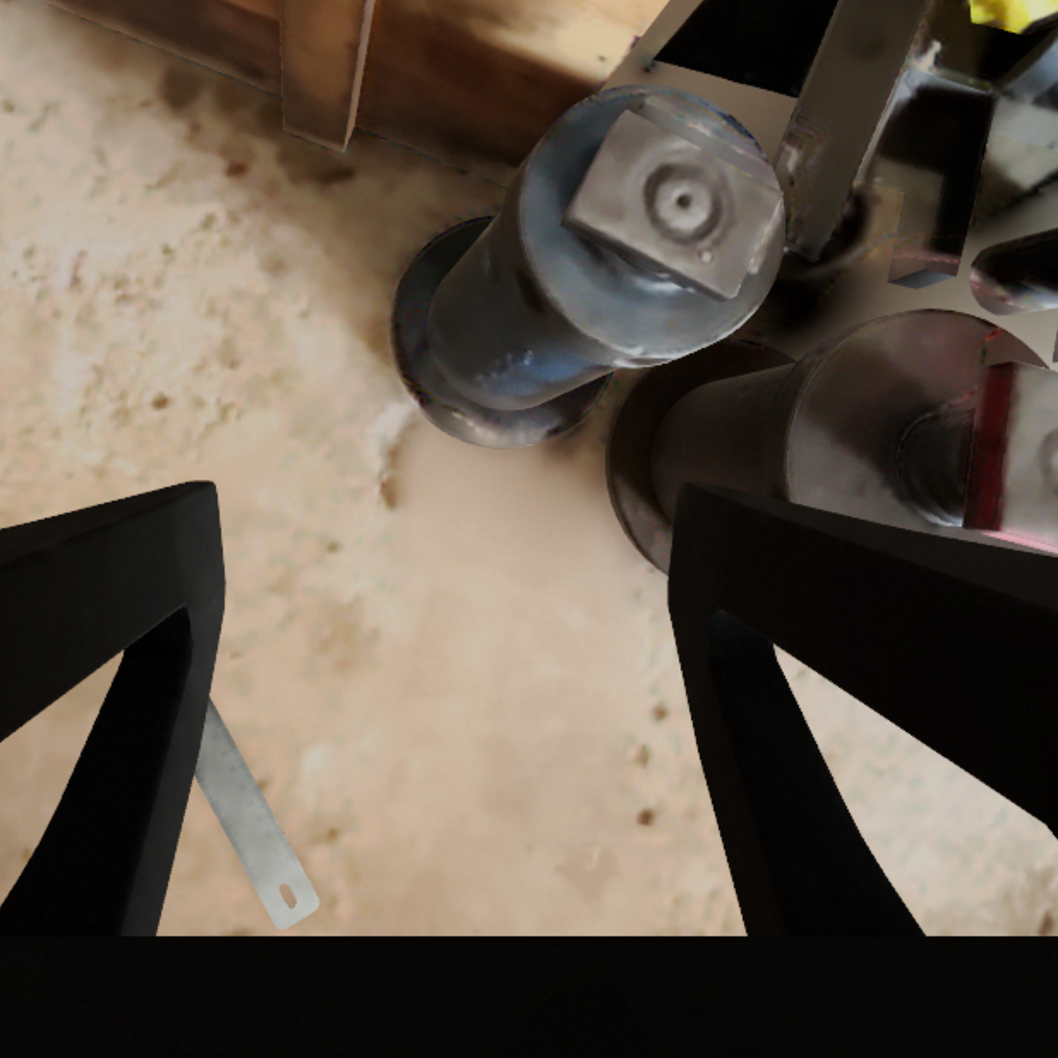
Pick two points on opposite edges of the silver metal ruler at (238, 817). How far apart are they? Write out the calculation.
Real size ≈ 2.9 cm
Edges: (221, 827), (267, 802)
Apparent size = √((267 − 221)² + (827 − 802)²) = 52 px
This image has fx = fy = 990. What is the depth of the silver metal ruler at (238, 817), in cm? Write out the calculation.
Distance = focal length × real size / apparent size = 990 × 2.9 / 52 = 55.2 cm
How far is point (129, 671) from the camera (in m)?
0.088
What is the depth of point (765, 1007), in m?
0.020
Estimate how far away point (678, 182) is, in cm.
35.0
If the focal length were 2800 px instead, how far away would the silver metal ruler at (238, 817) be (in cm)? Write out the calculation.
Distance = focal length × real size / apparent size = 2800 × 2.9 / 52 = 156.2 cm
